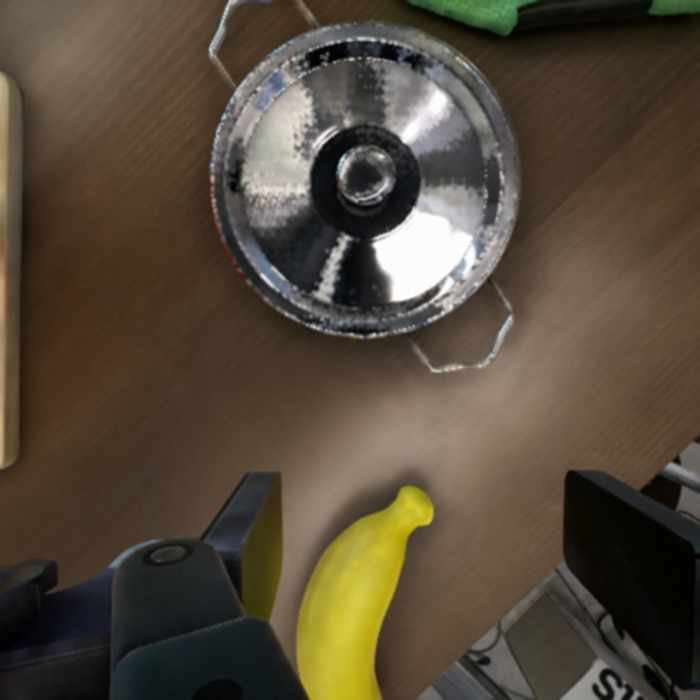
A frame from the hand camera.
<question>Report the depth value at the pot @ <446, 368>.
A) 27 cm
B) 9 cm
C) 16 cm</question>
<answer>C</answer>
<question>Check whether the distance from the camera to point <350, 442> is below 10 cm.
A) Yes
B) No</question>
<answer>B</answer>
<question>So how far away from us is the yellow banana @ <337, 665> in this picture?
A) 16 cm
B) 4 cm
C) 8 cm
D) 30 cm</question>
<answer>A</answer>
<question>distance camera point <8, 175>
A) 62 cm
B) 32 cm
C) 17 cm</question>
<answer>C</answer>
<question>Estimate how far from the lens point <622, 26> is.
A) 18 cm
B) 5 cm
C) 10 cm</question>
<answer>A</answer>
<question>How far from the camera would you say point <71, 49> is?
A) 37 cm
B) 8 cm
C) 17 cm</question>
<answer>C</answer>
